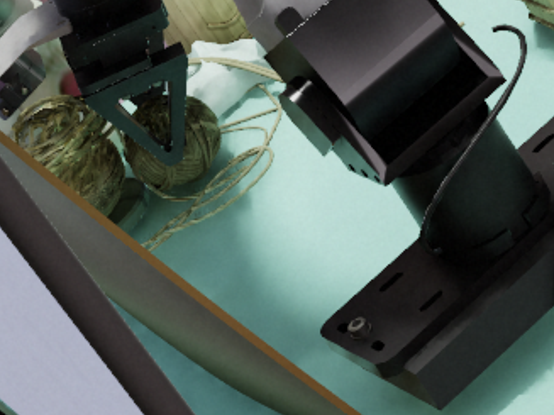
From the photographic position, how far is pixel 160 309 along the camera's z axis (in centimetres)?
122.2

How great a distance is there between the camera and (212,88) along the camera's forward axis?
5.433 feet

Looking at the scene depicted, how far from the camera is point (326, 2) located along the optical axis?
1223 millimetres

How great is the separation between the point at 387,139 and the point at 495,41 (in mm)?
308

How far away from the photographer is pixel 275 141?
1.595 meters

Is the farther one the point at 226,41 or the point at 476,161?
the point at 226,41

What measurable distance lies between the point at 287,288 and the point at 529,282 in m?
0.231

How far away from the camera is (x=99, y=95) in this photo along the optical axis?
1.517 metres

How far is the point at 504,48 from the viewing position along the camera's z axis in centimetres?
152.7

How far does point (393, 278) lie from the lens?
1293 mm

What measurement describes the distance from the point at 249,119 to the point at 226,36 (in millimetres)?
107

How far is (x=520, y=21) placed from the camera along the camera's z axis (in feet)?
5.059

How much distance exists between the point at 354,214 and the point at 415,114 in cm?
22.1

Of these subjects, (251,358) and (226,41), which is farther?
(226,41)

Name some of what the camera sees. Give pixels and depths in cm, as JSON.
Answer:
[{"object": "thin curved panel", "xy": [236, 356], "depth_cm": 120.3}]

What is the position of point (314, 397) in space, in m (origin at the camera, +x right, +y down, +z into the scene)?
(0.017, 0.087, 1.153)

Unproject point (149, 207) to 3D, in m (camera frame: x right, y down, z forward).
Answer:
(-0.082, 0.000, 1.618)
